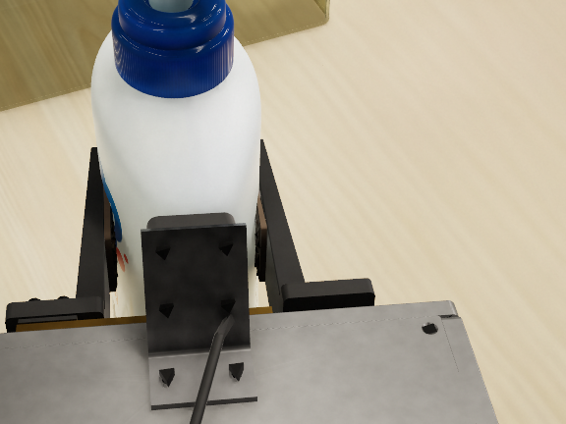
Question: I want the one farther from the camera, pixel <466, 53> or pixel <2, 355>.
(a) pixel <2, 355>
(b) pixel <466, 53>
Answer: b

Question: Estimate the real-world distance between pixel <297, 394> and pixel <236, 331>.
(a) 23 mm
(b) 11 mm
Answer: a

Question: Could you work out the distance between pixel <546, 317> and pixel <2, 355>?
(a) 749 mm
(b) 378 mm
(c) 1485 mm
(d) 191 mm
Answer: b

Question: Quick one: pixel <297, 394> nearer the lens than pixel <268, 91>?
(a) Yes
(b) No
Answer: a

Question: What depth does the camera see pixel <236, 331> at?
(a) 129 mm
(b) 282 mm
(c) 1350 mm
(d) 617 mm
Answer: b

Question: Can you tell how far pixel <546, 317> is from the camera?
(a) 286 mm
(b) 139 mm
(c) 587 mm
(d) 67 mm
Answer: c

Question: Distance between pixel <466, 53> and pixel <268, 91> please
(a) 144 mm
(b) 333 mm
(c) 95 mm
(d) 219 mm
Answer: a

